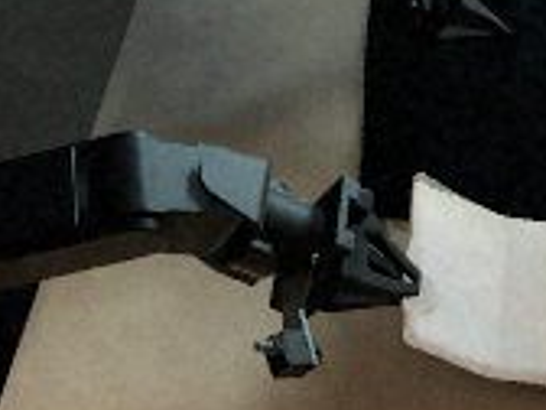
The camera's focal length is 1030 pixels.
**Question:** is the folded white towel at (x=511, y=284) nearer to camera compared to point (x=417, y=56)
(Y/N)
**Answer:** Y

**Question:** is point (x=518, y=53) nearer to camera compared to point (x=498, y=385)
(Y/N)
**Answer:** N

**Question:** is point (x=170, y=229) nearer to camera compared to point (x=225, y=86)
(Y/N)
**Answer:** Y

